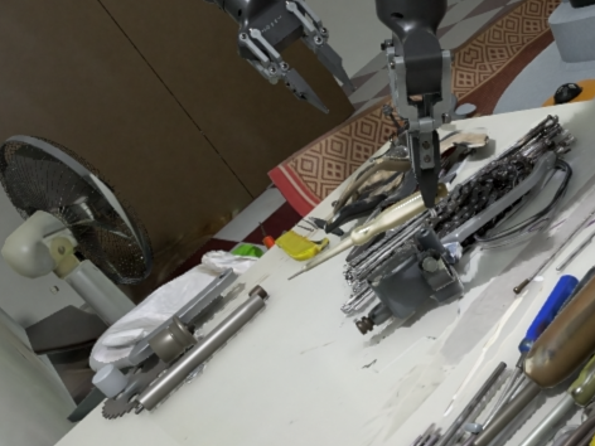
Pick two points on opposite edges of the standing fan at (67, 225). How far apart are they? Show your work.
Physical size ≈ 39.5 cm
Edge pixels: (3, 188), (149, 272)
Size in pixels = √((149 - 3)² + (272 - 188)²) = 168 px
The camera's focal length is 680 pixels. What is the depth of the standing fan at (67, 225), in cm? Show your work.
Distance from the camera = focal length · physical size / size in pixels = 680 · 39.5 / 168 = 159.9 cm
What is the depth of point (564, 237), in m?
0.59
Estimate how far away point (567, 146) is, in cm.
72.3
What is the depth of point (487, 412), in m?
0.48
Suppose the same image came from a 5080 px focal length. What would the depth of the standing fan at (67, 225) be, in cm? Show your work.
Distance from the camera = focal length · physical size / size in pixels = 5080 · 39.5 / 168 = 1194.4 cm
